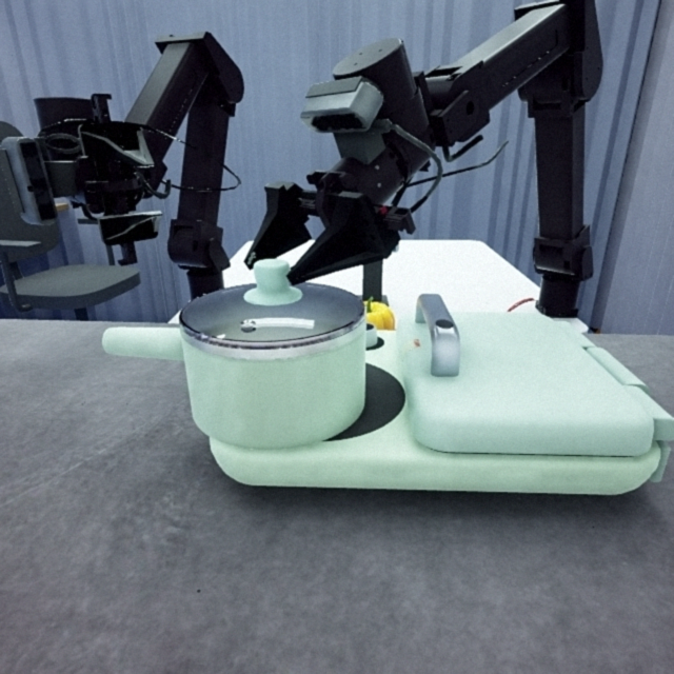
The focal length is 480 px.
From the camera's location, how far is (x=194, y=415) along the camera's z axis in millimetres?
408

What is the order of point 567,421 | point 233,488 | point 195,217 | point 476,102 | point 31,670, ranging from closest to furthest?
1. point 31,670
2. point 567,421
3. point 233,488
4. point 476,102
5. point 195,217

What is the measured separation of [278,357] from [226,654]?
18.5 cm

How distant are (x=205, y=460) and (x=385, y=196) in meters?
0.30

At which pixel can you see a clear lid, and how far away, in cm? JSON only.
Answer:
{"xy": [236, 309], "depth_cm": 38.3}

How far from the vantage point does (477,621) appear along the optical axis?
11.83 inches

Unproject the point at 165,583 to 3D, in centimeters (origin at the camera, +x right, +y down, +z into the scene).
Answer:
(-11.7, 16.9, 32.7)

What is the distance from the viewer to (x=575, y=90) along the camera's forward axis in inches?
23.13

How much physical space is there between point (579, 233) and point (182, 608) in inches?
28.05

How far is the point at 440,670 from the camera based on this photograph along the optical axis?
0.27 meters

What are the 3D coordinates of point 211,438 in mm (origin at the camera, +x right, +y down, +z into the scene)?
(-104, 84, 394)

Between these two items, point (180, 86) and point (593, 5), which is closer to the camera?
point (593, 5)

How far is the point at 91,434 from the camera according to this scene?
493mm

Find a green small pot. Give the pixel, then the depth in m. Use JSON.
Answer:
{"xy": [245, 416], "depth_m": 0.365}

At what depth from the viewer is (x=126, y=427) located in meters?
0.51

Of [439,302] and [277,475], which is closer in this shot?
[277,475]

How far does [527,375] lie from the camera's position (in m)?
0.42

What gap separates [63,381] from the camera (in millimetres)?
600

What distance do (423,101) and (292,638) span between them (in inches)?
17.13
